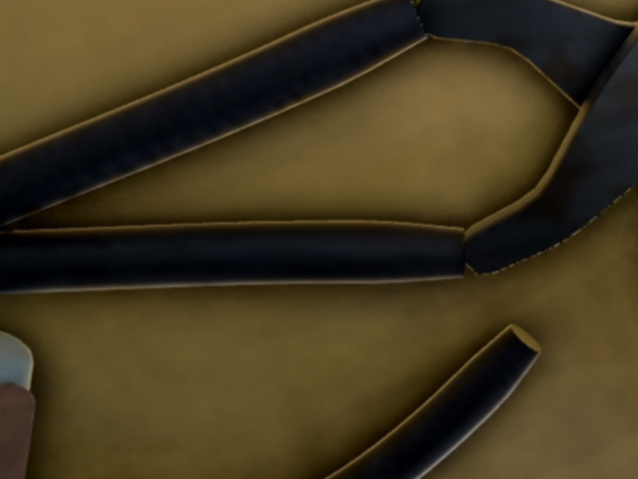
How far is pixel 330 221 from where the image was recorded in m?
0.119

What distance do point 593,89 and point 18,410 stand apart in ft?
0.249

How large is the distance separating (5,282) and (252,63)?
0.040 m

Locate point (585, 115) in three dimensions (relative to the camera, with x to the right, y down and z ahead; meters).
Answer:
(0.030, -0.014, 0.110)

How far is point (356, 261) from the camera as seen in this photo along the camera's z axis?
0.381 ft

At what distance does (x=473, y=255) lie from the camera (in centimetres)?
11.6

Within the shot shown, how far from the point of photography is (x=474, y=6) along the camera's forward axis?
0.109m

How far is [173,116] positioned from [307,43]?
0.017 m

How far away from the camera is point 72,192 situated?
11.6 cm

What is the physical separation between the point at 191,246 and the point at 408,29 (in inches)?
1.39

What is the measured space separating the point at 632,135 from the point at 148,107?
5.4 cm

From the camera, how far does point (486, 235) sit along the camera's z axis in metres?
0.115

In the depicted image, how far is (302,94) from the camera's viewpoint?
0.111m

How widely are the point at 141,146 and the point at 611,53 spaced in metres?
0.054

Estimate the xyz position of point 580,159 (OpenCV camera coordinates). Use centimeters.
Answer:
(2.9, -0.9, 11.1)

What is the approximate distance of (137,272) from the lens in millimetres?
118

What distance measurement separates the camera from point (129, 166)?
115mm

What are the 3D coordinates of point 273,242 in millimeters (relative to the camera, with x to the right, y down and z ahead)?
(-5, 0, 117)
